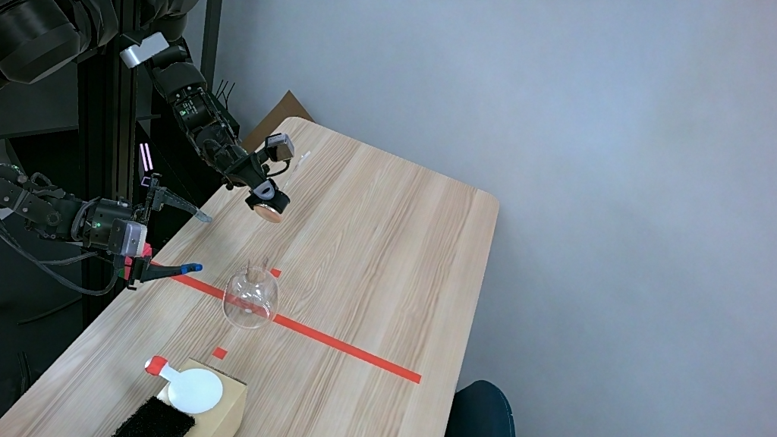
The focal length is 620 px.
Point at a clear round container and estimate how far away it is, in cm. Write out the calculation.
Position in the image: (252, 297)
Edge pixels: (244, 329), (263, 253)
Size in pixels = √((263 − 244)² + (329 − 253)²) = 78 px
Actual size ≈ 13.8 cm
Distance from the camera = focal length × actual size / size in pixels = 620 × 13.8 / 78 = 109.7 cm
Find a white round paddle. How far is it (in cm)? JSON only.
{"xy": [199, 389], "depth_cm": 85.5}
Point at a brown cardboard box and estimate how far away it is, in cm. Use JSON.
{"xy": [221, 423], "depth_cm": 82.8}
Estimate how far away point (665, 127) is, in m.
1.25
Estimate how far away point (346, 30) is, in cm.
193.5
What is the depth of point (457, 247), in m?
1.42
